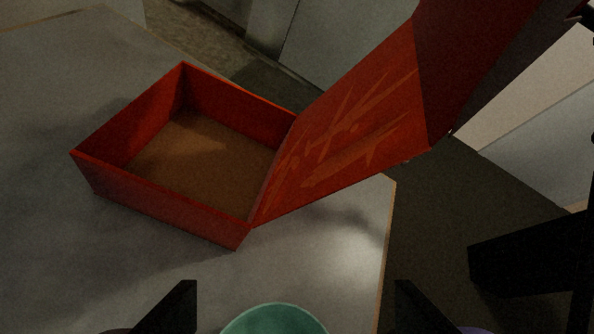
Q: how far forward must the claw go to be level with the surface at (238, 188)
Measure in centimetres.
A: Around 28.1 centimetres forward.
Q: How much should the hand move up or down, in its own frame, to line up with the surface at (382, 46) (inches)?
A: Go 7.8 inches up.
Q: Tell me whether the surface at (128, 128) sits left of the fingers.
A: Yes.
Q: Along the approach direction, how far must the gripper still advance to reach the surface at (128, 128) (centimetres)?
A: 20.2 centimetres along the approach axis.
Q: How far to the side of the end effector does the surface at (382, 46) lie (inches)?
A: For the surface at (382, 46): 3.9 inches right.
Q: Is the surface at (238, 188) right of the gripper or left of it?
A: Left, that's it.
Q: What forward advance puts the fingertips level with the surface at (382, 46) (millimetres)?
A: Close to 162 millimetres.
